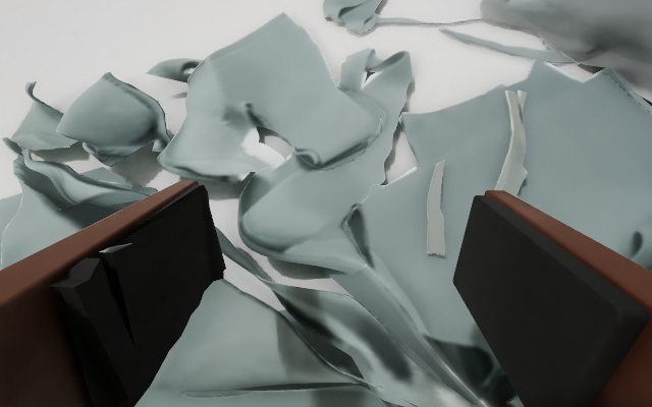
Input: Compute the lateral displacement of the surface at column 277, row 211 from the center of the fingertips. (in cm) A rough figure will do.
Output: 3 centimeters left.
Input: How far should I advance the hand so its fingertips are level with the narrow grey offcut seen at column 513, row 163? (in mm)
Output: 86 millimeters.
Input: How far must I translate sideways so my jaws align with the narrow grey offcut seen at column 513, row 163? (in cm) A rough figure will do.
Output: 9 centimeters right.
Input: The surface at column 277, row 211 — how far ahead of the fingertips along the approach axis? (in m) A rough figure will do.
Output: 0.05 meters.
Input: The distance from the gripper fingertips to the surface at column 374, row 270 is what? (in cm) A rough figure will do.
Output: 7 centimeters.
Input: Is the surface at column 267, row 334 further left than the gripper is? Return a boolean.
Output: True
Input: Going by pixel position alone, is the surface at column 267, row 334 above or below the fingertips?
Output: Below.
